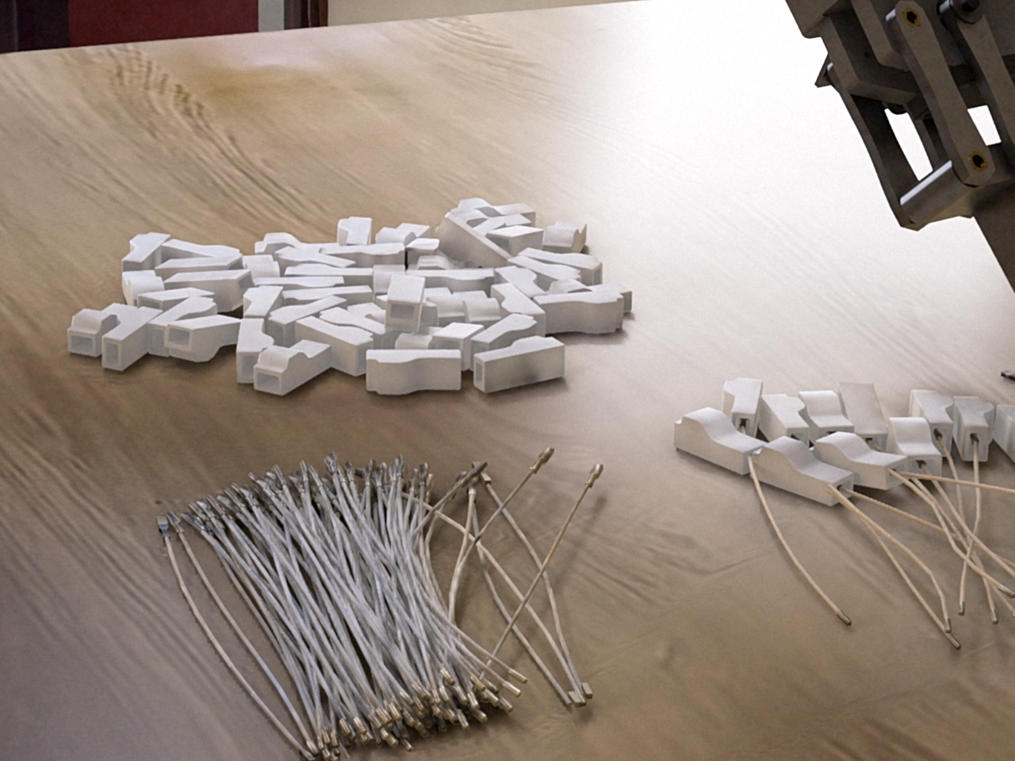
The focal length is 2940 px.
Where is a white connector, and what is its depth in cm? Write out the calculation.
Pixel: (522, 367)
Endpoints: (474, 372), (564, 352)
Size in pixels = √((564 - 474)² + (372 - 352)²) = 92 px
Real size ≈ 2.7 cm
Depth = focal length × real size / size in pixels = 2940 × 2.7 / 92 = 86.3 cm
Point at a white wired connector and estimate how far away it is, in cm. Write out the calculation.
Pixel: (721, 444)
Endpoints: (709, 461), (727, 416)
Size in pixels = √((727 - 709)² + (461 - 416)²) = 48 px
Real size ≈ 1.4 cm
Depth = focal length × real size / size in pixels = 2940 × 1.4 / 48 = 85.8 cm
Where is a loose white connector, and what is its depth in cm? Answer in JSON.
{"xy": [397, 316], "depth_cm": 84.9}
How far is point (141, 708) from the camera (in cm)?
65.4
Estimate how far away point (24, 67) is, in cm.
115.0
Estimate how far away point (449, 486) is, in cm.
77.3
